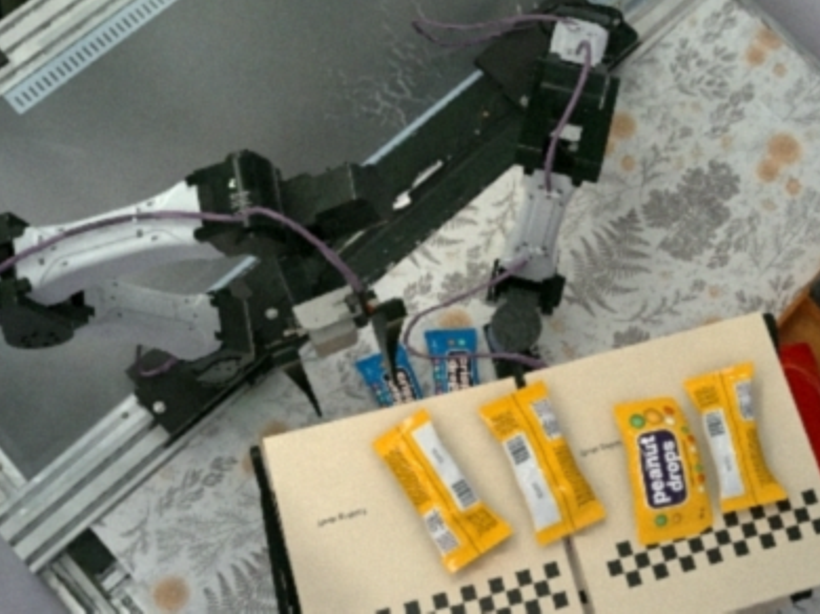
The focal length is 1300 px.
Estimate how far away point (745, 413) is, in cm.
114.3
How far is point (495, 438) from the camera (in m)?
1.147
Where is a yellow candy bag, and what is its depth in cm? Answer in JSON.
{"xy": [680, 509], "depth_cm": 112.1}
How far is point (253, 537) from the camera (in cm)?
153.7
